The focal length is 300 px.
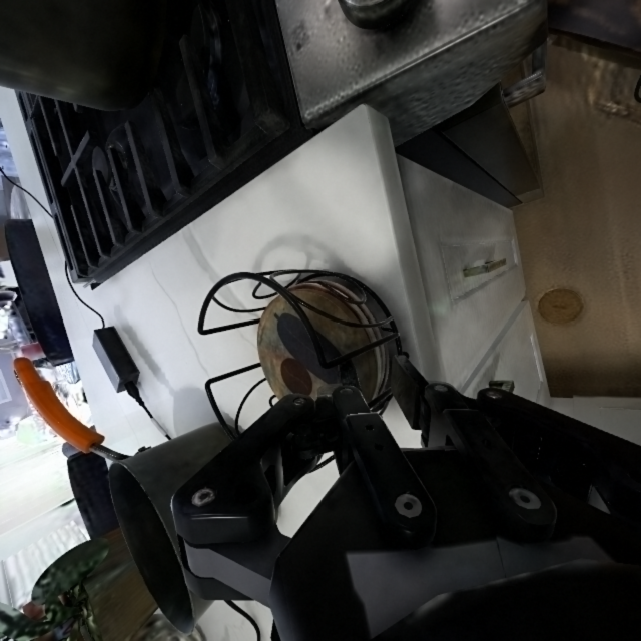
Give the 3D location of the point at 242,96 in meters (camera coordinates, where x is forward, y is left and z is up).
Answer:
(0.280, 0.071, 0.206)

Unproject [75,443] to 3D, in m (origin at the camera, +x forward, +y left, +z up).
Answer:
(0.323, 0.260, -0.130)

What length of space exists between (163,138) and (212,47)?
91 millimetres

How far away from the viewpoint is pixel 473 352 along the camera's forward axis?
0.35 meters

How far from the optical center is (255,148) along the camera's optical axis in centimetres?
22.9

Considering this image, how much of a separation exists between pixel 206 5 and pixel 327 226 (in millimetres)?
241

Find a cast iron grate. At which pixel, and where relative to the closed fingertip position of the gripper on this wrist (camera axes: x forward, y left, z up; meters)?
[269,121], offset (0.037, 0.062, 0.163)

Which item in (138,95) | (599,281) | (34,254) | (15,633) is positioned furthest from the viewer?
(34,254)

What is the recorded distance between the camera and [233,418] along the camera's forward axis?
0.36 metres

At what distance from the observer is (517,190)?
634mm

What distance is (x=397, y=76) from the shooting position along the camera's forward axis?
0.18m

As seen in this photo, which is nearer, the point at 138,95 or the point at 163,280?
the point at 138,95

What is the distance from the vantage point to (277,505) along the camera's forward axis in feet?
0.33

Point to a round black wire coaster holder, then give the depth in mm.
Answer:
[310,330], 141 mm

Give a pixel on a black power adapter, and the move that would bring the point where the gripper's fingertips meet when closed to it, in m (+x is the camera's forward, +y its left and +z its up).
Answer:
[122, 368], offset (0.338, 0.356, -0.050)

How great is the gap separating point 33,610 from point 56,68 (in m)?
0.93

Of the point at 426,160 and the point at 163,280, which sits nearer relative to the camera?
the point at 426,160

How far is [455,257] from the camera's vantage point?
35.8 centimetres

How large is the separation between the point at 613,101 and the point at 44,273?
5.199 ft

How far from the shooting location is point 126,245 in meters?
0.40
